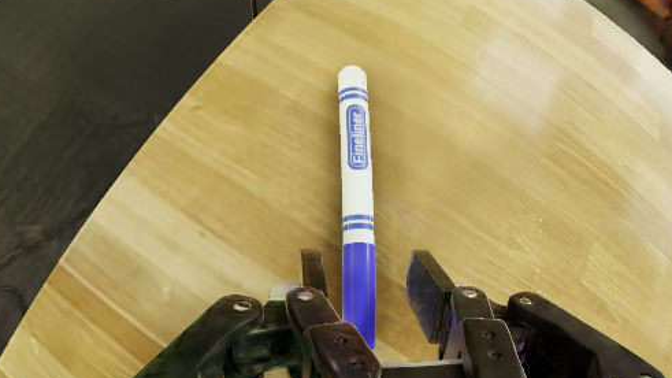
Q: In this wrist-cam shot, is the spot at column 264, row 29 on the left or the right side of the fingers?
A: In the photo, the spot at column 264, row 29 is found to the left of the gripper.
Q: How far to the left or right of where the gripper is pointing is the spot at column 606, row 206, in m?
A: The arm's lateral step to align the jaws with the spot at column 606, row 206 is 0.158 m to the right.
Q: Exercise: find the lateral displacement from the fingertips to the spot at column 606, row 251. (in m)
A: For the fingers to line up with the spot at column 606, row 251, the hand should shift 0.151 m to the right.
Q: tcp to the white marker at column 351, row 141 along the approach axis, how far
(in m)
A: Projected onto the approach axis, the distance from the fingertips to the white marker at column 351, row 141 comes to 0.038 m.
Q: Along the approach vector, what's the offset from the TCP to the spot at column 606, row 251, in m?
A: Measured along the approach axis, the fingertips are short of the spot at column 606, row 251 by 0.022 m.
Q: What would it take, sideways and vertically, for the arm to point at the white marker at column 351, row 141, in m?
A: Pointing the fingers straight at the white marker at column 351, row 141 calls for a shift of 0.001 m to the left and 0.045 m up.
